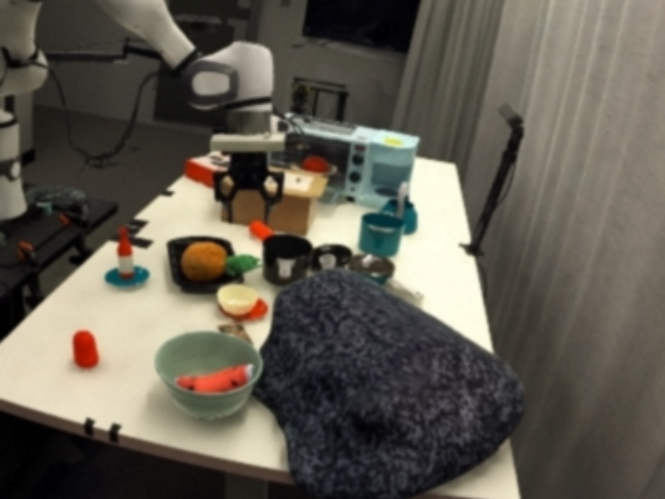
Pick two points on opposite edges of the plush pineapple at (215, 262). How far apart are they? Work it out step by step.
True span ≈ 16.4 cm
Opposite edges: (181, 262), (257, 262)
Apparent span = 257 - 181 = 76 px
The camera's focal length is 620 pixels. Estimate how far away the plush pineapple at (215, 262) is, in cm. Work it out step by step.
Depth = focal length · true span / apparent span = 620 · 16.4 / 76 = 133.8 cm
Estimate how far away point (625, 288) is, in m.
1.212
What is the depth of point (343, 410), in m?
0.831
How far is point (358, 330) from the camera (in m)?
0.938
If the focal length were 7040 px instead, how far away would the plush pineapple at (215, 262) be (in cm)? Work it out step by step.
Depth = focal length · true span / apparent span = 7040 · 16.4 / 76 = 1519.2 cm
